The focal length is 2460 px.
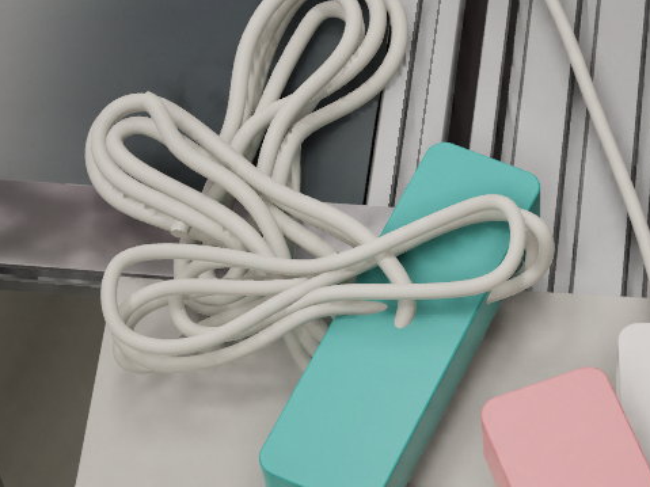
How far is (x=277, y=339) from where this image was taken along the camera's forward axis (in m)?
0.957

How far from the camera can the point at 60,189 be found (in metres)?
1.039

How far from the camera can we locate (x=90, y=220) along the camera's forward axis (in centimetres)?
103.0

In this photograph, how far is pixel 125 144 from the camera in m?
1.050

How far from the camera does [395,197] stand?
1.036m

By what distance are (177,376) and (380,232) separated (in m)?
0.104

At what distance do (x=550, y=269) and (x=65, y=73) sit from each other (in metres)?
0.231

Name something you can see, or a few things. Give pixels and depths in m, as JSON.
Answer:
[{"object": "off-white cord", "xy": [607, 144], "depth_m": 1.028}]

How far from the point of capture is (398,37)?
1059mm

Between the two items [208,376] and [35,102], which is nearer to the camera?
[208,376]

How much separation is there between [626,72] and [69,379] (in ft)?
2.928

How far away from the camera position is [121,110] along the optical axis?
1.009 m

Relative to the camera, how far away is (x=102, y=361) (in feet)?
3.269

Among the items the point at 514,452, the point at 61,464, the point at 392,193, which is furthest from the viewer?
the point at 61,464

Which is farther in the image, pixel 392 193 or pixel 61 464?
pixel 61 464

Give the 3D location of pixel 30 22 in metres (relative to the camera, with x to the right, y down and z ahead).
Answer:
(-0.130, -0.098, 1.090)

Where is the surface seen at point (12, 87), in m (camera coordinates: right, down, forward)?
(-0.136, -0.068, 1.071)

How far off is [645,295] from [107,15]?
272mm
